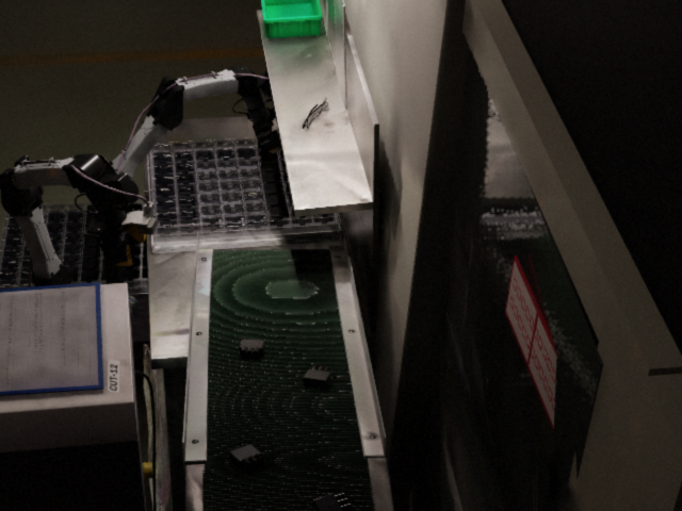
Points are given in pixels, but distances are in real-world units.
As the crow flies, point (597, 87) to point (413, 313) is 3.1 feet.
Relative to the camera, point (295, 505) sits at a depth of 7.8 feet.
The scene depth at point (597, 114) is 7.1 feet.
